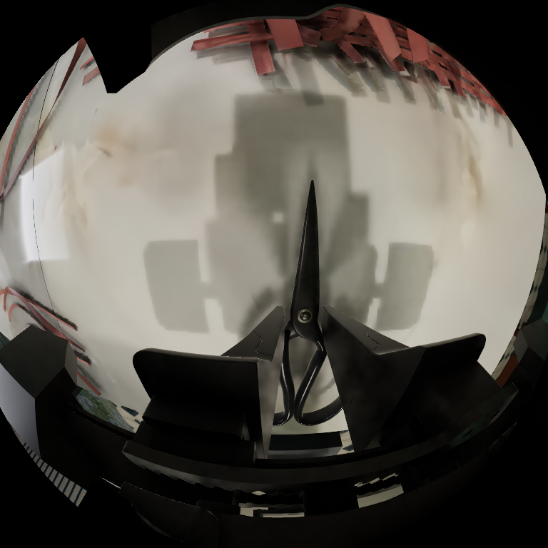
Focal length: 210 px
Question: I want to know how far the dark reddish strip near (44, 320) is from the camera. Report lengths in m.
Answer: The dark reddish strip near (44, 320) sits about 0.138 meters away.

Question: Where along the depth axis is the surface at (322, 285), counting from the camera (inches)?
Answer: Somewhere near 4.9 inches.

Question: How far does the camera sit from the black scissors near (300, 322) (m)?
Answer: Depth: 0.103 meters.

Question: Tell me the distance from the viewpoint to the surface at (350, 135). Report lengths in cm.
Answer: It's 9.6 centimeters away.

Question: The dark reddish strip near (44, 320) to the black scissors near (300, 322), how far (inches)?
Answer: Somewhere around 11.5 inches.

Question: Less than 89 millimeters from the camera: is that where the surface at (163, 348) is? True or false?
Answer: false

